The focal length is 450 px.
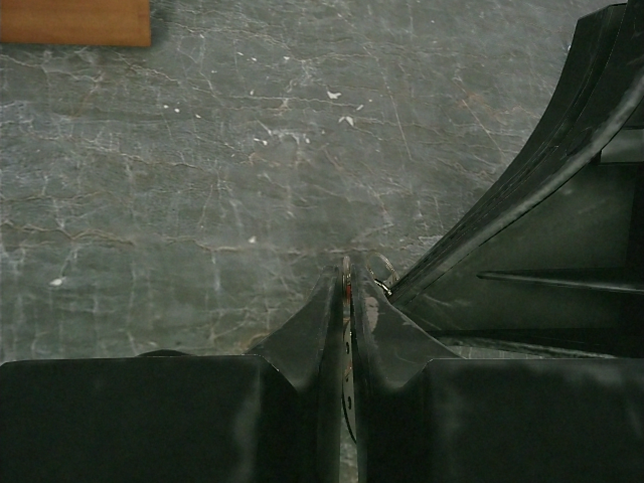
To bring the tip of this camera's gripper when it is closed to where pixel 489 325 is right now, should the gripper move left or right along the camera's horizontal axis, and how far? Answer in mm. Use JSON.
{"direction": "right", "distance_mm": 48}

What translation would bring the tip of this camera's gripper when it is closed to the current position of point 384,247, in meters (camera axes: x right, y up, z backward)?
(0.036, 0.002, -0.163)

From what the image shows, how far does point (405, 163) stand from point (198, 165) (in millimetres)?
152

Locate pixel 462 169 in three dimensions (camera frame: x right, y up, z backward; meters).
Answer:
(0.111, 0.057, -0.355)

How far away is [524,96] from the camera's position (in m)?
0.419

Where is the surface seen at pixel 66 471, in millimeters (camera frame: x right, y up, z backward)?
(-16, -14, -27)

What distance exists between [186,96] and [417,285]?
0.233m

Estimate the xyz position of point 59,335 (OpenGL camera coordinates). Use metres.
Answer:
(-0.131, -0.047, -0.223)

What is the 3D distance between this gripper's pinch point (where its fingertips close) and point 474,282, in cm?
4.2

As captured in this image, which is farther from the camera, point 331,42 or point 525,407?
point 331,42

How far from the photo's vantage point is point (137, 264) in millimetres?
249

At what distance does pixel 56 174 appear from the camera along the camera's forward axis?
0.839 feet

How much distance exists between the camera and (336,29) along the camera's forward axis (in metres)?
0.378

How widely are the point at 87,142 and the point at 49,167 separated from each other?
0.086ft

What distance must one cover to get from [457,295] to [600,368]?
0.117 m

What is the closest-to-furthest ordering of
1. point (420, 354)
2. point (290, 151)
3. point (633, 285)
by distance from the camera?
point (420, 354), point (633, 285), point (290, 151)

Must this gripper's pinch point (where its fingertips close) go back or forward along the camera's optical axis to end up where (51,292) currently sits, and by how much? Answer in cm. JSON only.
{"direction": "forward", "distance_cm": 9.1}

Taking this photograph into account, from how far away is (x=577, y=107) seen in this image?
135 millimetres

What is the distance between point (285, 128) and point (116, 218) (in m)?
0.130

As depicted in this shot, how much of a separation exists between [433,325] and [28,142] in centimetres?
24.9

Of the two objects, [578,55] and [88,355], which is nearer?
[578,55]

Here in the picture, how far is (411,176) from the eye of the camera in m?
0.336

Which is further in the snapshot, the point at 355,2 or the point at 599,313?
the point at 355,2

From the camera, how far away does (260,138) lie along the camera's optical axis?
0.309 meters

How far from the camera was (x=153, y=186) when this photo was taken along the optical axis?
0.270 metres

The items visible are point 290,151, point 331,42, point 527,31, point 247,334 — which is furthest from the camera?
point 527,31

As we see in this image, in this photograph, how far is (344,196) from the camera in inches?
12.20
